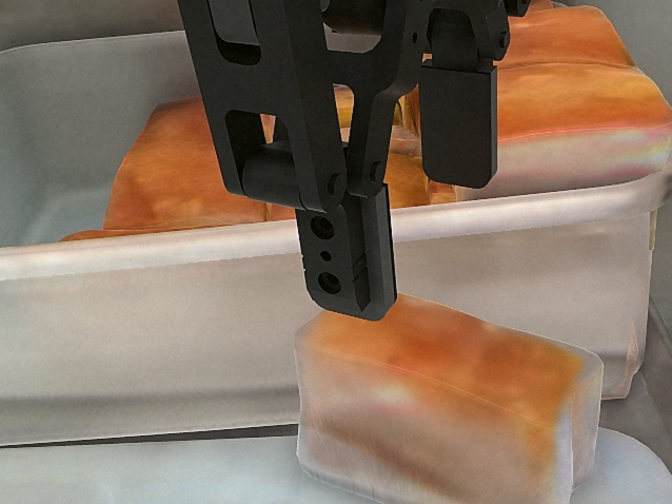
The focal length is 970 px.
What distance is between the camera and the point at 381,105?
21.5 cm

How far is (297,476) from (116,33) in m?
0.344

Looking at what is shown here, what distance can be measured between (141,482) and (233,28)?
0.206 metres

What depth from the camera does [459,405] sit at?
0.289 meters

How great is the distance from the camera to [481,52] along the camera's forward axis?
27.4 cm

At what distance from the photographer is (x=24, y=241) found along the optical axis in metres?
0.553

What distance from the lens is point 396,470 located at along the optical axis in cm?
31.0

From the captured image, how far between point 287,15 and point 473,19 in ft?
0.334

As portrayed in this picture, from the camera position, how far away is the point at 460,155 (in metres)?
0.293

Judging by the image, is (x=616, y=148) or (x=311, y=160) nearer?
(x=311, y=160)

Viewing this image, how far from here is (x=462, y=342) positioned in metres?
0.308

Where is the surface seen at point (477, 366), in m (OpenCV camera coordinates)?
(0.044, 0.035, 0.299)

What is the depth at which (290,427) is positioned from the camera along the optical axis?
39.9cm

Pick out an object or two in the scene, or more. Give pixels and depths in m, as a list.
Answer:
- small orange pork block (408, 442): 0.301 m

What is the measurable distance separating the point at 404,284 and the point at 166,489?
0.115 m

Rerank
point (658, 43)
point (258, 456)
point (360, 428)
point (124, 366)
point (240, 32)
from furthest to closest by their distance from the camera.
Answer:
point (658, 43)
point (124, 366)
point (258, 456)
point (360, 428)
point (240, 32)

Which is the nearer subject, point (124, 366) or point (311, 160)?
point (311, 160)

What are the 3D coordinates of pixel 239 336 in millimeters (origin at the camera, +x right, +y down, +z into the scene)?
(-38, 33, 376)
